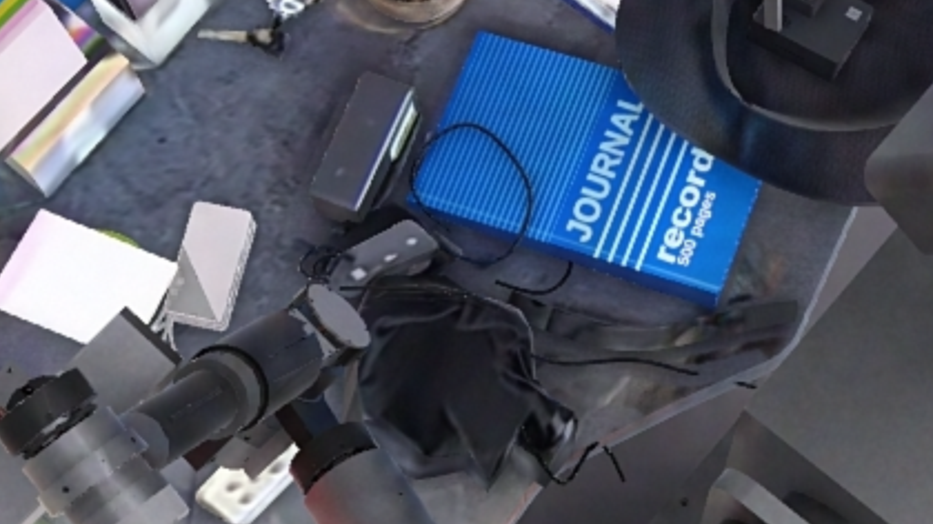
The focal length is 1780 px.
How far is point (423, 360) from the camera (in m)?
1.494
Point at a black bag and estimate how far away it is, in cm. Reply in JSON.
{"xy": [480, 389], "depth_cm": 149.1}
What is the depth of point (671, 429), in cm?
244.4
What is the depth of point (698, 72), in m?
1.511
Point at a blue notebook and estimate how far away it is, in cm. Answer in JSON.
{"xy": [605, 203], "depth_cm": 154.8}
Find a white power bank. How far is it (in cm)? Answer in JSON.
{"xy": [212, 258], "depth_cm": 155.1}
